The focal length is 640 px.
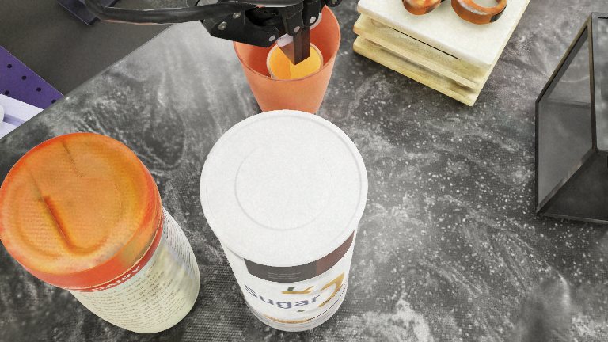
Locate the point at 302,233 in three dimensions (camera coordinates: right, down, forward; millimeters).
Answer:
(-1, 28, 290)

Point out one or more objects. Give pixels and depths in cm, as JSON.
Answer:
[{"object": "container", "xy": [114, 260], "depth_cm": 29.5}]

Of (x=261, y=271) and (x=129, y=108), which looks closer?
(x=261, y=271)

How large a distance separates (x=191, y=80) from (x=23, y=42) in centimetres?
35.5

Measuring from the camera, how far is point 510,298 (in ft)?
1.474

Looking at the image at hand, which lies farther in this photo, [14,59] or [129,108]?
[14,59]

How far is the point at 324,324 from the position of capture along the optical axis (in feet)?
1.456

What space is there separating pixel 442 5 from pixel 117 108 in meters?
0.267

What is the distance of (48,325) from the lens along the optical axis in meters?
0.446

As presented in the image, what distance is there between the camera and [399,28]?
47.8 centimetres

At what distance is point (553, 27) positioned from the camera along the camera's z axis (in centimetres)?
54.3

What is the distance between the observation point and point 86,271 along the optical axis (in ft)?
0.951

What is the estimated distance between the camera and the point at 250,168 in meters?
0.302

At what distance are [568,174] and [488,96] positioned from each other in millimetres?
124

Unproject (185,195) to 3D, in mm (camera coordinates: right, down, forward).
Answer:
(-90, 18, 485)

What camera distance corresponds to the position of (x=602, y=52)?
400 millimetres

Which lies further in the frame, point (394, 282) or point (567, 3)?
point (567, 3)
